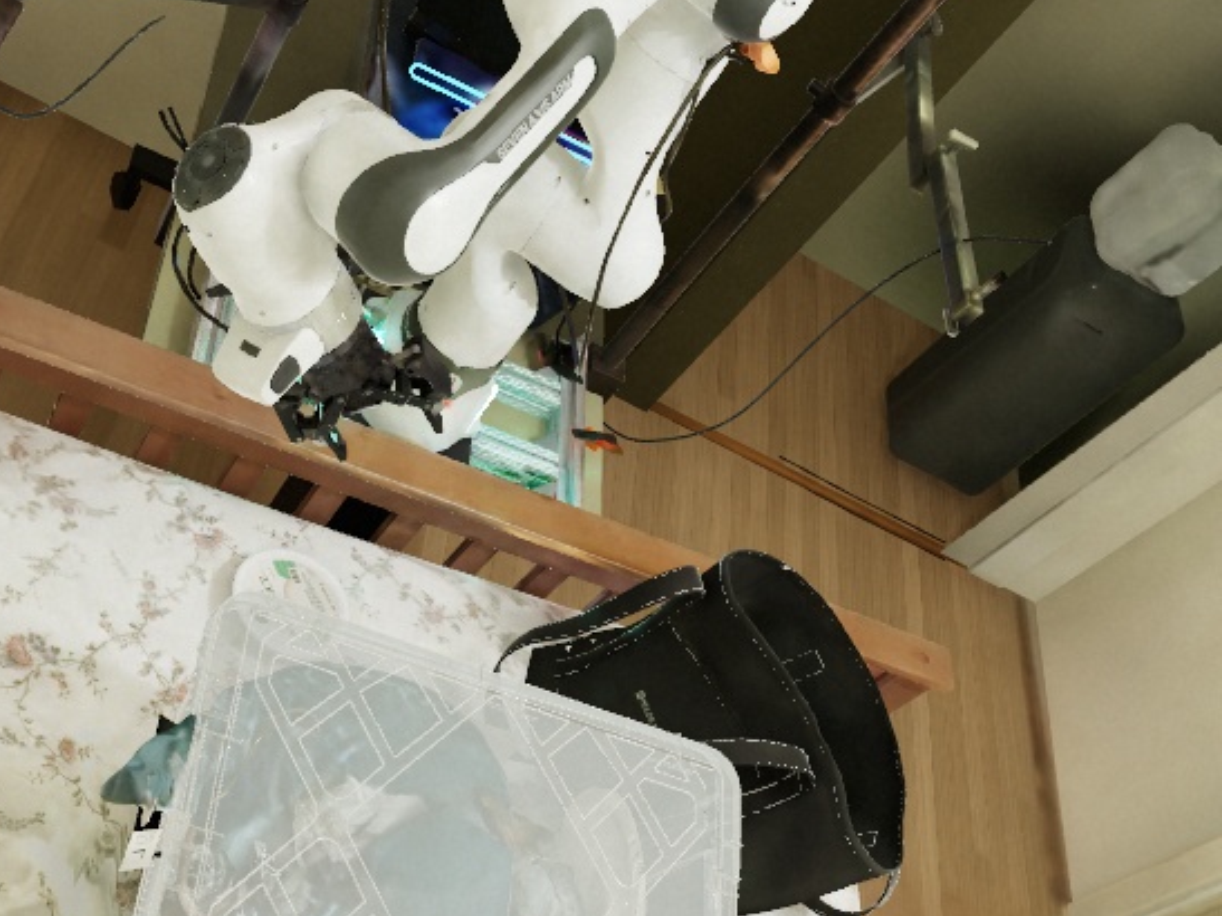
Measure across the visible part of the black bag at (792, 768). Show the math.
True size ≈ 40.6 cm
Opposite edges: (619, 594), (897, 873)
Size in the image = √((897 − 619)² + (873 − 594)²) = 394 px
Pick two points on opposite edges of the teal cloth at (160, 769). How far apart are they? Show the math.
True size ≈ 4.5 cm
Opposite edges: (141, 748), (180, 790)
Size in the image = √((180 − 141)² + (790 − 748)²) = 57 px
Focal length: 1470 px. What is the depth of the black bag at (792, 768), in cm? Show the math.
Distance from the camera = focal length × true size ÷ size in the image = 1470 × 40.6 ÷ 394 = 151.5 cm
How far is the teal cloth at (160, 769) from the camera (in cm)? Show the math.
Distance from the camera = focal length × true size ÷ size in the image = 1470 × 4.5 ÷ 57 = 116.1 cm
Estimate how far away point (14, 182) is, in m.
2.784
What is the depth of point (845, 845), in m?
1.463
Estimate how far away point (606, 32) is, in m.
1.086
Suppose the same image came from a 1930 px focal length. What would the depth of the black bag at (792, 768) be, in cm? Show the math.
Distance from the camera = focal length × true size ÷ size in the image = 1930 × 40.6 ÷ 394 = 198.9 cm
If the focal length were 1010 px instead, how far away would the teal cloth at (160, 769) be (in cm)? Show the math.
Distance from the camera = focal length × true size ÷ size in the image = 1010 × 4.5 ÷ 57 = 79.7 cm
